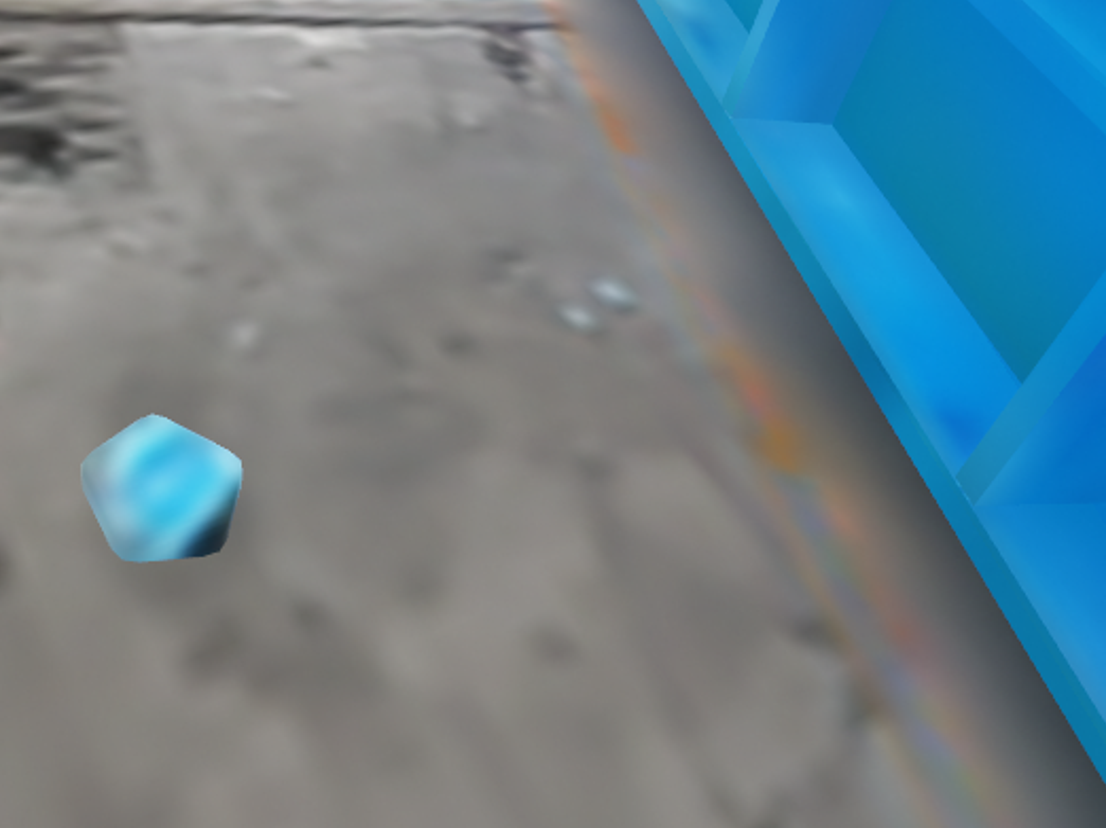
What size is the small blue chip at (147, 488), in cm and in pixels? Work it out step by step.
Actual span ≈ 1.6 cm
Edges: (82, 488), (241, 488)
Span in pixels = 241 - 82 = 159 px
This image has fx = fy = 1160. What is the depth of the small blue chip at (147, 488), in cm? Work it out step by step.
Depth = focal length · actual span / span in pixels = 1160 · 1.6 / 159 = 11.7 cm
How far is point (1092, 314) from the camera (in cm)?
9.8
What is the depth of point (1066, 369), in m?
0.10
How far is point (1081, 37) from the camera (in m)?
0.10
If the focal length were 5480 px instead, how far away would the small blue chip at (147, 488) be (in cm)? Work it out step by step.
Depth = focal length · actual span / span in pixels = 5480 · 1.6 / 159 = 55.1 cm
